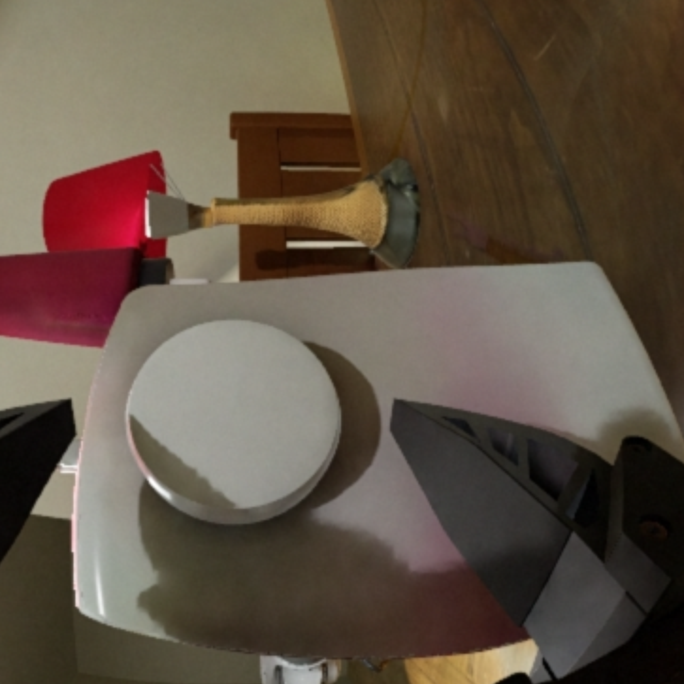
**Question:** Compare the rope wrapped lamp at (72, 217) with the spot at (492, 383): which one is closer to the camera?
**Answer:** It looks like the spot at (492, 383) is nearer.

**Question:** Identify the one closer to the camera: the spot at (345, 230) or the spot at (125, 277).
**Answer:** The nearer one is the spot at (125, 277).

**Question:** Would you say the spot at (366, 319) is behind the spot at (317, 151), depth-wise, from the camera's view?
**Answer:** nope

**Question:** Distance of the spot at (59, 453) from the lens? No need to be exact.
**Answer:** Roughly 0.10m from the viewpoint.

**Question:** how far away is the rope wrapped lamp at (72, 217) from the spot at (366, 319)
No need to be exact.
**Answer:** That's roughly 0.42m.

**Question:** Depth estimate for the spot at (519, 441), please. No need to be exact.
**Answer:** 0.09m or so.

